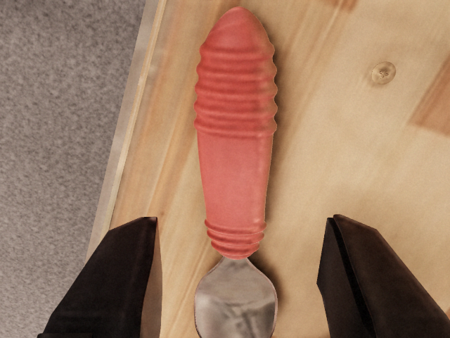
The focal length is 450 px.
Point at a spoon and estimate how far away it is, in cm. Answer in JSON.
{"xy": [245, 74], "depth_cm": 12.0}
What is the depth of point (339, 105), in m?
0.140
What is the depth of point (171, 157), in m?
0.150
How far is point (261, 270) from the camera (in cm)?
17.6
